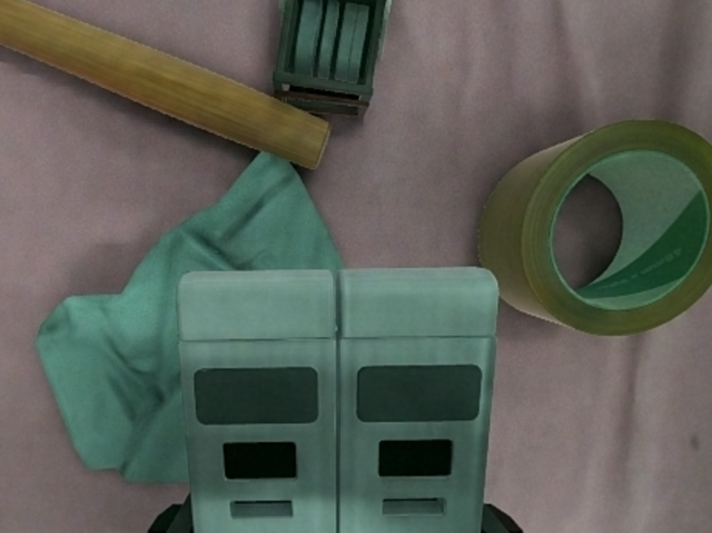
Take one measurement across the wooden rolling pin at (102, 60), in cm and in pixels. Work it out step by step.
Physical size ~ 2.8 cm
Opposite edges: (94, 83), (113, 34)
Size in pixels = sqrt((113 - 94)**2 + (83 - 34)**2) = 53 px
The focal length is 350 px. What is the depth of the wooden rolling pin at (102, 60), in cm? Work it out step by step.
Depth = focal length * physical size / size in pixels = 350 * 2.8 / 53 = 18.5 cm
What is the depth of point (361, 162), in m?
0.217
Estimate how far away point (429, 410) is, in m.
0.068
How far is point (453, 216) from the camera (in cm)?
22.2
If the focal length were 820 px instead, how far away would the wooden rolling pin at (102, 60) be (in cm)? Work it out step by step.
Depth = focal length * physical size / size in pixels = 820 * 2.8 / 53 = 43.3 cm
